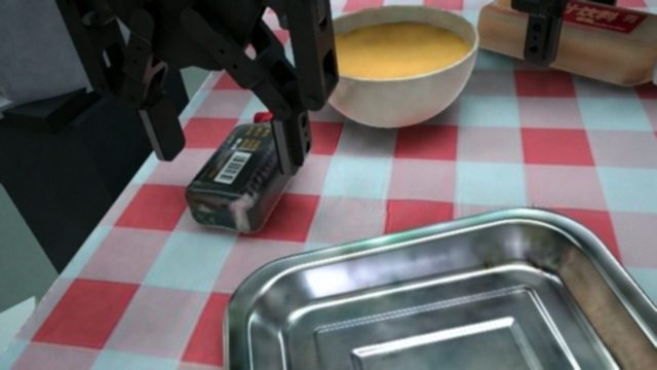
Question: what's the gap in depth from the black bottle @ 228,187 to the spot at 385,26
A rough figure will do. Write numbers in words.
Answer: Eleven centimetres.

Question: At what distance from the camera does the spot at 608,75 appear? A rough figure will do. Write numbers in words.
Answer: Thirty-eight centimetres.

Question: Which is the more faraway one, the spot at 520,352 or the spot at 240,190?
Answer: The spot at 240,190.

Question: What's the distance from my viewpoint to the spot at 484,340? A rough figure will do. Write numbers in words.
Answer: Twenty-four centimetres.

